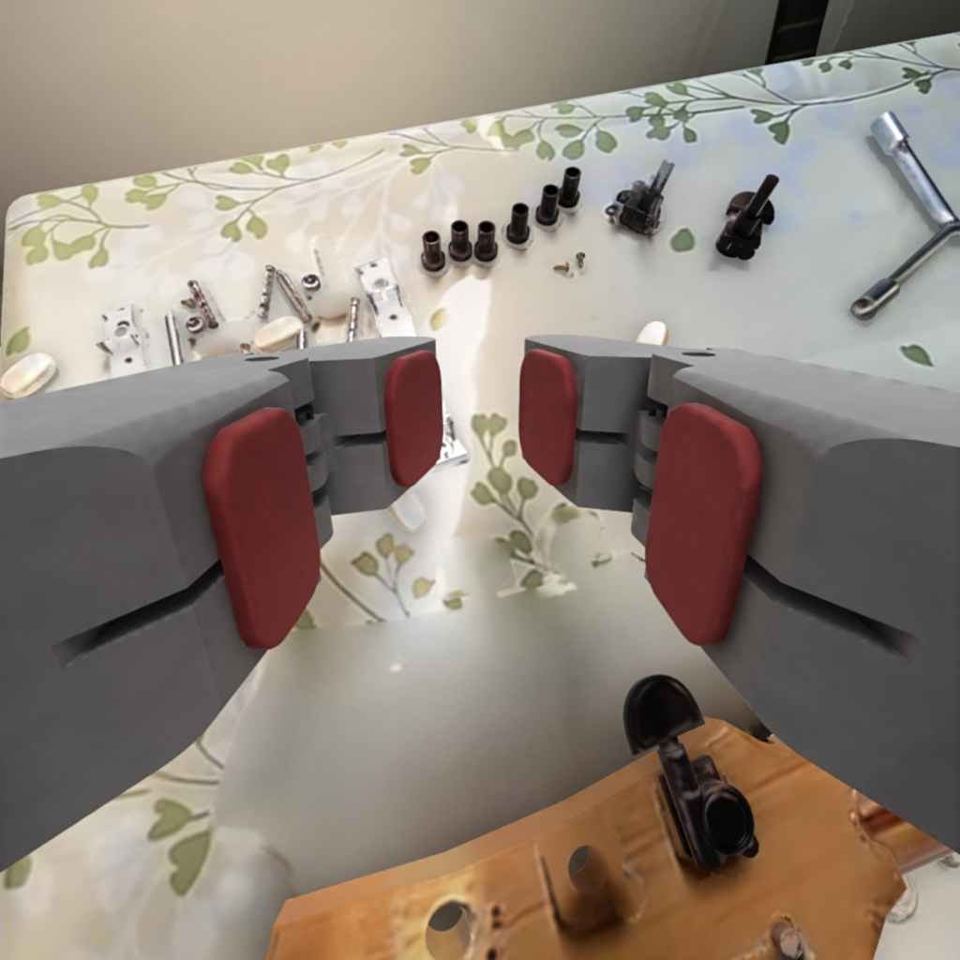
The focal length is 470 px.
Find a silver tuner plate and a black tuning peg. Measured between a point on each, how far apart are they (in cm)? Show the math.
Silver tuner plate: at (378, 270), depth ~ 21.2 cm
Black tuning peg: at (733, 234), depth ~ 21.1 cm
Difference across the image ~ 15.9 cm
Depth difference = 21.2 - 21.1 = 0.1 cm
Distance = sqrt(difference across the image**2 + depth difference**2) = sqrt(15.9**2 + 0.1**2) = 15.9 cm
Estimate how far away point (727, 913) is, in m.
0.118
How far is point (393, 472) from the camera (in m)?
0.109
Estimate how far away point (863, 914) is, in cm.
12.3
